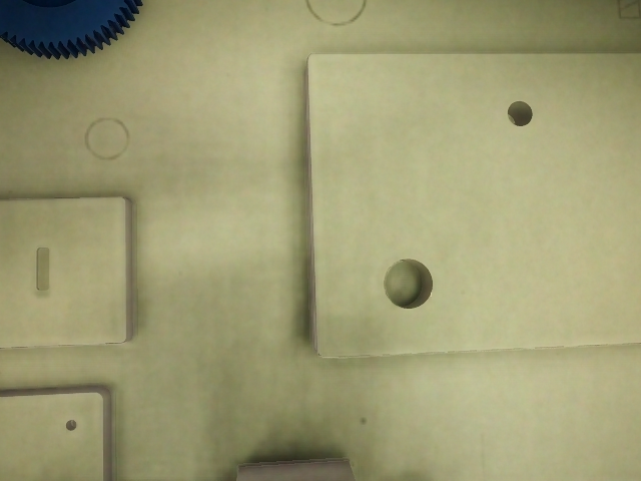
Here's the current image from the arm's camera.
1. What's the distance from my viewpoint to the surface at (465, 25) in centimetres? Round it.
Approximately 21 cm
2. distance camera the surface at (611, 125)
Measure in centimetres. Round it.
Approximately 19 cm
3. What depth would a depth sensor at the camera report for the surface at (92, 470) in centimetres? Round it.
Approximately 17 cm
4. Could you tell me how far apart the surface at (203, 281) and the surface at (156, 67) really are in centimetres? Round it.
Approximately 8 cm
5. Say the depth of the surface at (203, 281). Measure in centimetres. Round it.
Approximately 19 cm
6. Would the surface at (292, 386) be more than 46 cm from the camera in this shot?
No
7. Tell me the distance from the viewpoint to the surface at (156, 67). Measure in centimetres. Round it.
Approximately 20 cm
